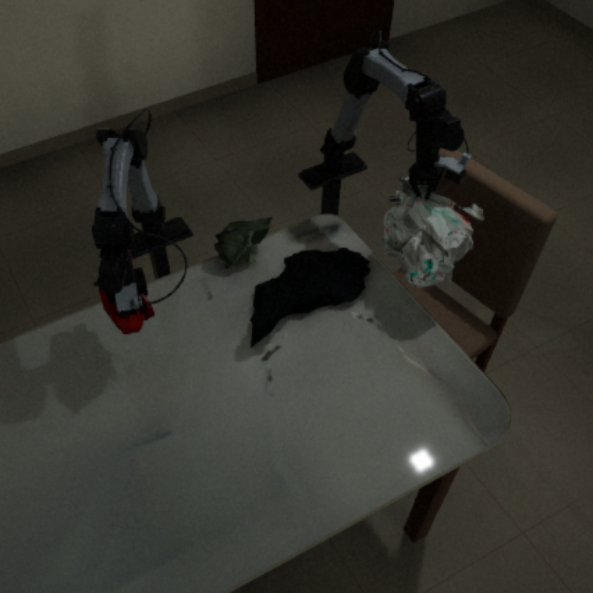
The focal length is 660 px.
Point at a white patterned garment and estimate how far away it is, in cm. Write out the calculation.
Location: (440, 238)
Edges: (385, 214), (459, 258)
Span in the image = √((459 − 385)² + (258 − 214)²) = 86 px
Physical span ≈ 23.9 cm
Depth = focal length × physical span / span in the image = 660 × 23.9 / 86 = 183.4 cm
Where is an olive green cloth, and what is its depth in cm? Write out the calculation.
Location: (228, 252)
Edges: (241, 221), (246, 264)
Span in the image = √((246 − 241)² + (264 − 221)²) = 43 px
Physical span ≈ 12.3 cm
Depth = focal length × physical span / span in the image = 660 × 12.3 / 43 = 188.8 cm
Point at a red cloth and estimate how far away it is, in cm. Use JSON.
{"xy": [128, 322], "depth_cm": 157.8}
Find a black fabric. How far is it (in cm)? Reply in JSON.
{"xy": [301, 276], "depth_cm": 191.1}
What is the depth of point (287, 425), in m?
1.661
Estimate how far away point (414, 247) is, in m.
1.716
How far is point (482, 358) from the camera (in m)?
2.366
